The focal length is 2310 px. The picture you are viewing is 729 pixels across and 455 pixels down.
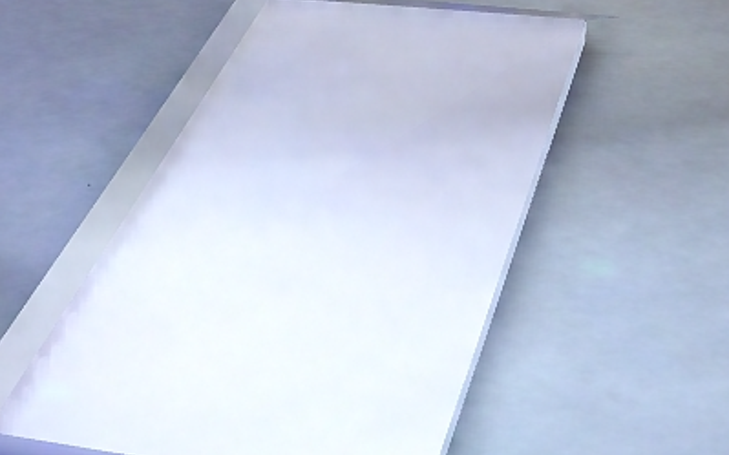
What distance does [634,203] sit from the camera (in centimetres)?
30.6

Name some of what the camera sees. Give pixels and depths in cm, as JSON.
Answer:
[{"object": "flat white rectangle", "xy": [309, 242], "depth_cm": 28.7}]

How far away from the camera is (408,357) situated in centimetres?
26.5

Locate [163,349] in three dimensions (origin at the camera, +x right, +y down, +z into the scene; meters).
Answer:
(-0.023, 0.014, 0.265)

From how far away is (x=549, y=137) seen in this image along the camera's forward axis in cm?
31.6

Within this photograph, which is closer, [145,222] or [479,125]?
[145,222]

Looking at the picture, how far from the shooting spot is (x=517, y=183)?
30.1cm

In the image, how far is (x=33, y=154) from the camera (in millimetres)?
315

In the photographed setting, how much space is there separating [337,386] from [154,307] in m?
0.027

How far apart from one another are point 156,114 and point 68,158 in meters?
0.017

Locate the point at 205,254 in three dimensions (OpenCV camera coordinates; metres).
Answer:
(-0.019, 0.003, 0.283)

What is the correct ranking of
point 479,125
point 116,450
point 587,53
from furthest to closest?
point 587,53, point 479,125, point 116,450

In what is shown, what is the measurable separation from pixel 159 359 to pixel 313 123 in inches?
2.43

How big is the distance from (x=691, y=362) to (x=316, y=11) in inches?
3.97

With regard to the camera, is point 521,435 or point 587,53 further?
point 587,53

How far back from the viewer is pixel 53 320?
0.267m

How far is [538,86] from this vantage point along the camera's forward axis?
0.326m

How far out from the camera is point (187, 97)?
12.58 inches
